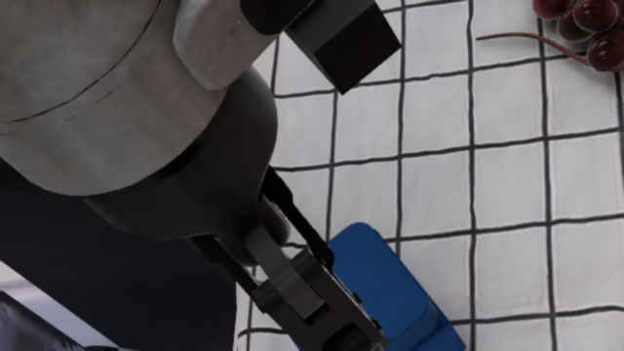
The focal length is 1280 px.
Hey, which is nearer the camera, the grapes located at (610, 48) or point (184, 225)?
Point (184, 225)
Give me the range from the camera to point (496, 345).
24.0 inches
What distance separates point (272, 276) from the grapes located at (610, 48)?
10.9 inches
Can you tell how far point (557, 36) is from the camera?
26.6 inches
